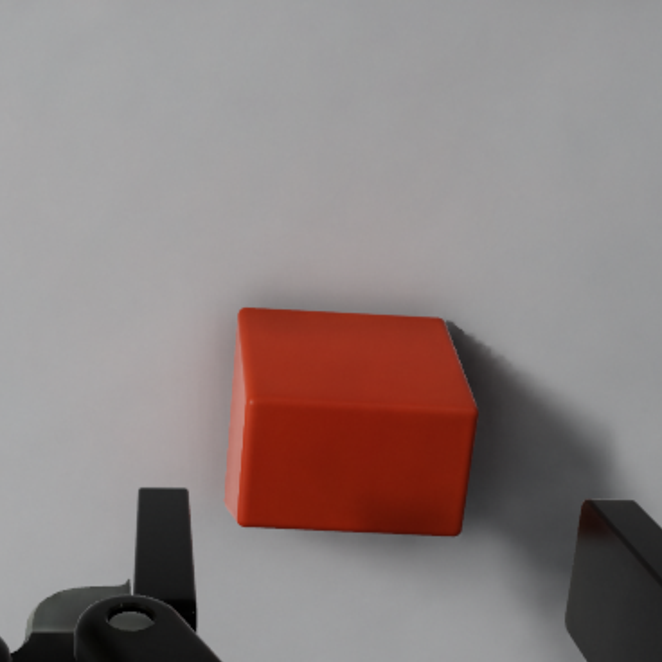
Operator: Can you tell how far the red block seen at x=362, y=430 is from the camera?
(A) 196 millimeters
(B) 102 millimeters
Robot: A
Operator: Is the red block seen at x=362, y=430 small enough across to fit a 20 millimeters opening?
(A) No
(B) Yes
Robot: A
